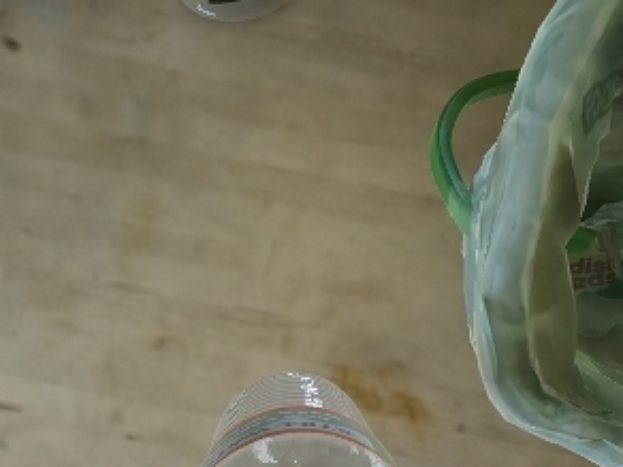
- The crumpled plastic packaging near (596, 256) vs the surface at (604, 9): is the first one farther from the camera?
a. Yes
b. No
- a. Yes
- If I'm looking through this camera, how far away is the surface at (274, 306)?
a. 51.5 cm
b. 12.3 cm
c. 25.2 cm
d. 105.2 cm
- a. 51.5 cm
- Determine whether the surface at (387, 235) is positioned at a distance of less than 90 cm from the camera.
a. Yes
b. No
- a. Yes
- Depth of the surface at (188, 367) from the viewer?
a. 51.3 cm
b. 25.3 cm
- a. 51.3 cm
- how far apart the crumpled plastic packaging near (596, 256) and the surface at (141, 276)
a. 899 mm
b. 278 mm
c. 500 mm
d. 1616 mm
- b. 278 mm
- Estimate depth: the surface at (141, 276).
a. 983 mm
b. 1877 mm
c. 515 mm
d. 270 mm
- c. 515 mm
